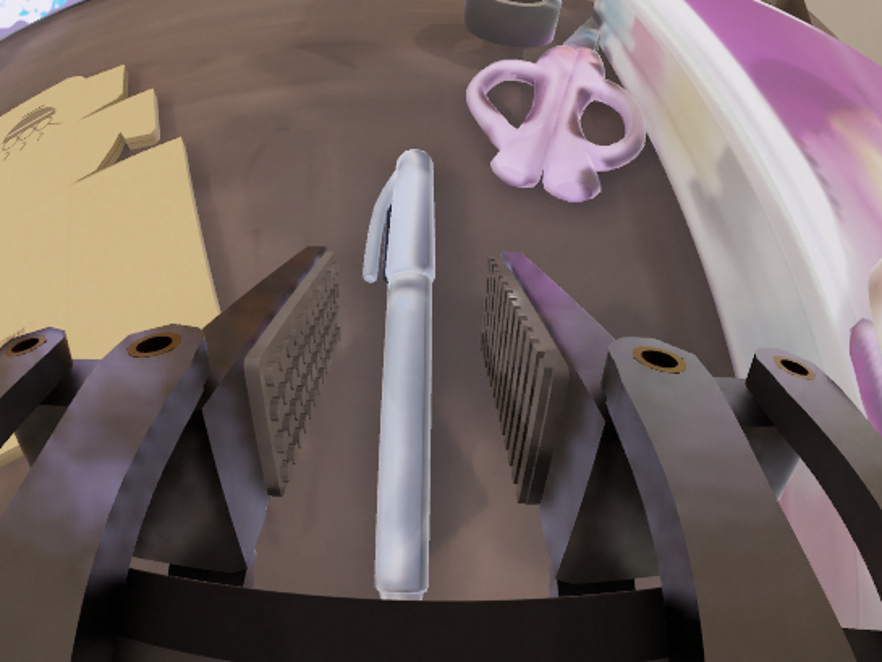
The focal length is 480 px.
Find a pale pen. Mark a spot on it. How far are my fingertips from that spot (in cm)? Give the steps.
Where the fingertips would meet: pixel (412, 301), depth ≈ 10.3 cm
Pale pen: pixel (408, 552), depth ≈ 9.8 cm
Forward = object depth - fingertip depth = 9.8 - 10.3 = -0.5 cm
Right of the fingertips ≈ -0.1 cm
Down from the fingertips ≈ 5.4 cm
Straight-line distance = sqrt(forward^2 + right^2 + down^2) = sqrt((-0.5)^2 + (-0.1)^2 + 5.4^2) = 5.4 cm
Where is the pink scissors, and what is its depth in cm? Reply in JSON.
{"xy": [557, 75], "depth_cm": 16.5}
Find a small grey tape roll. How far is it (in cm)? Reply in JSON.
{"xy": [499, 0], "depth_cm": 14.8}
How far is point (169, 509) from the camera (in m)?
0.047
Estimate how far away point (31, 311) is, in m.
0.124
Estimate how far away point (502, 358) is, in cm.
8.1
